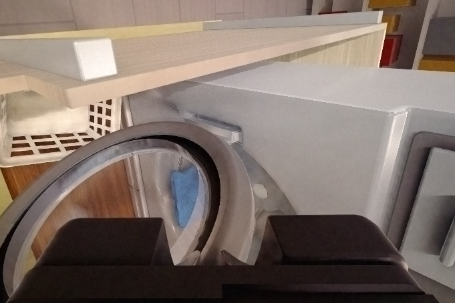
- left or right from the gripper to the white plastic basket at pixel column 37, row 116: Left.
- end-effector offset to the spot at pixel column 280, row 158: Right: 6.7 centimetres; up: 0.5 centimetres; forward: 10.2 centimetres.
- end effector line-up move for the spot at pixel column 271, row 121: Right: 5.6 centimetres; up: 3.9 centimetres.
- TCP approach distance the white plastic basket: 22.8 centimetres.
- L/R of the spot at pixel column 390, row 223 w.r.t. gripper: Right.
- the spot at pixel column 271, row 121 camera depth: 23.5 centimetres.
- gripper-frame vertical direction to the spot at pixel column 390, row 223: Down.
